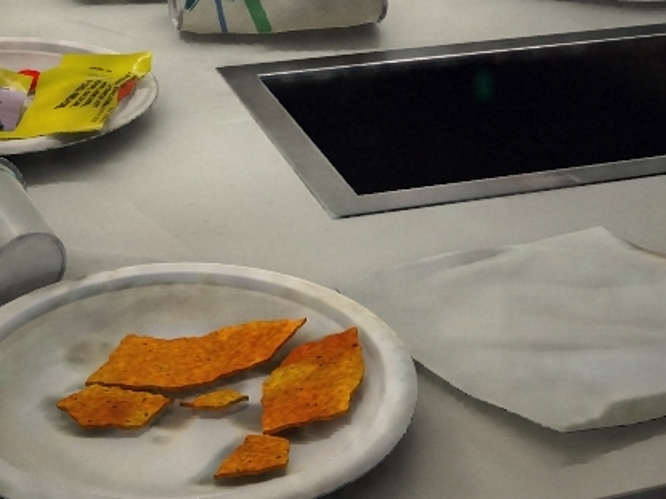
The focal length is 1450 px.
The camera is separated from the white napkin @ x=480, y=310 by 21 inches.
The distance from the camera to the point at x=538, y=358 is 19 inches.
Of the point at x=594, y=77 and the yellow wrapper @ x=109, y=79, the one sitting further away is the point at x=594, y=77.
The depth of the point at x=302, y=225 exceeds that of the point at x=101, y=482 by 6 inches.
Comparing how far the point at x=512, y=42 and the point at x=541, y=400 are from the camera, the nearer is the point at x=541, y=400.
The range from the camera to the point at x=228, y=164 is 25 inches.
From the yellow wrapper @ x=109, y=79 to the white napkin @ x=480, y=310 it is 9 inches.
